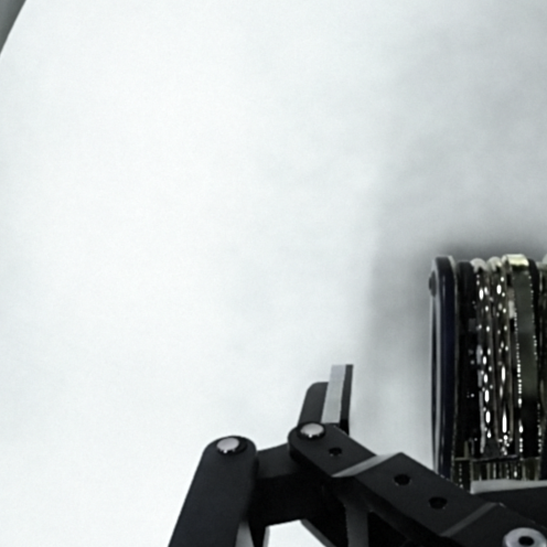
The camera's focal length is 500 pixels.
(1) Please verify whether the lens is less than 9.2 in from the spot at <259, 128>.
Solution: yep
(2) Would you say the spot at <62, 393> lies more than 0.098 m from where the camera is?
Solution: yep
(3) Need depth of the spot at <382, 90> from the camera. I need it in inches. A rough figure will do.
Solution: ~6 in
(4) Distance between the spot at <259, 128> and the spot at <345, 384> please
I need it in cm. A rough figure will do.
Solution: ~9 cm
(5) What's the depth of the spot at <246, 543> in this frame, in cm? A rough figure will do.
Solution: ~9 cm
